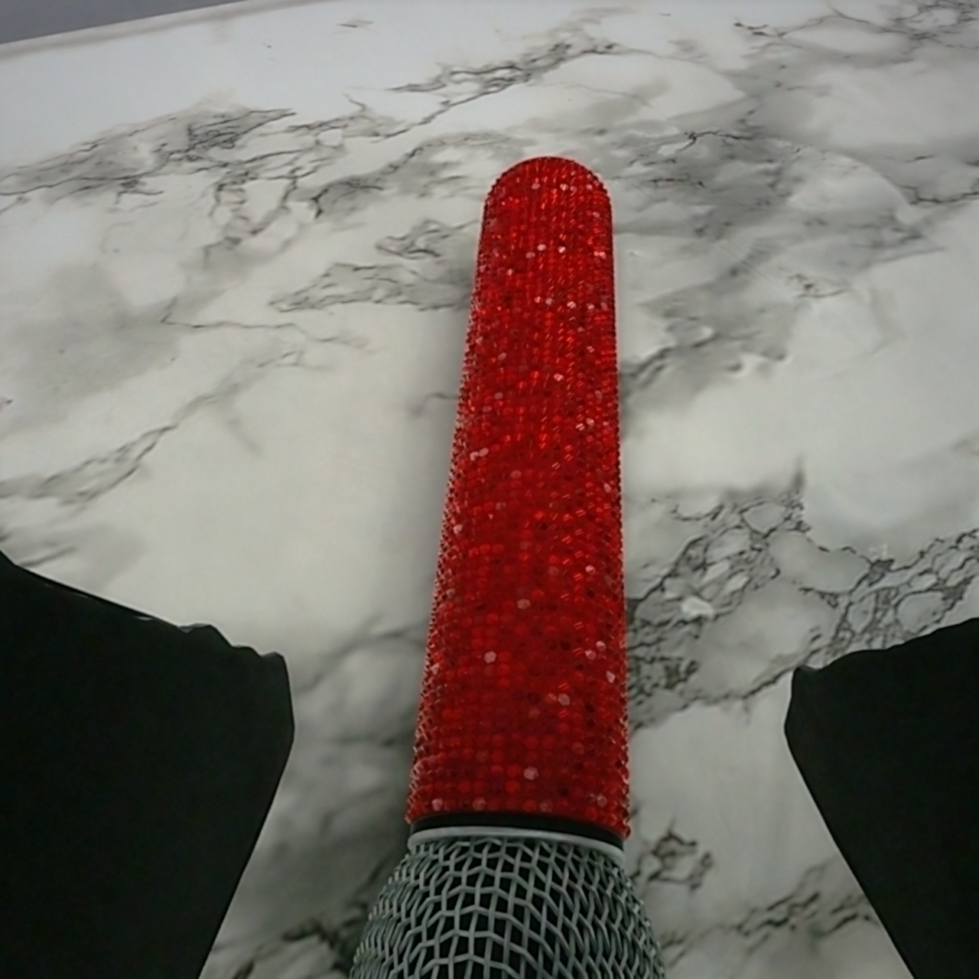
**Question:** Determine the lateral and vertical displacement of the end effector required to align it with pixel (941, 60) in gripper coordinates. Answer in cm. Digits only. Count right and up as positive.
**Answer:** [19.4, 10.7]

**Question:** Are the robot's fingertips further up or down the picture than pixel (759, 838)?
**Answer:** up

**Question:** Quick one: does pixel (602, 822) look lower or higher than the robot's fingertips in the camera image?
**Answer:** lower

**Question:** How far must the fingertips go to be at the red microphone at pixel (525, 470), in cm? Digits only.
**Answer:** 6.2

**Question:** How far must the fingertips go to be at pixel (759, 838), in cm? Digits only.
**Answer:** 9.8

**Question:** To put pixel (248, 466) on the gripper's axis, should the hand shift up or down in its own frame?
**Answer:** down

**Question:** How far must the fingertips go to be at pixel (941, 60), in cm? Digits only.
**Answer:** 37.3

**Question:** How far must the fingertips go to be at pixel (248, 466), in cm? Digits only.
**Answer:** 12.8

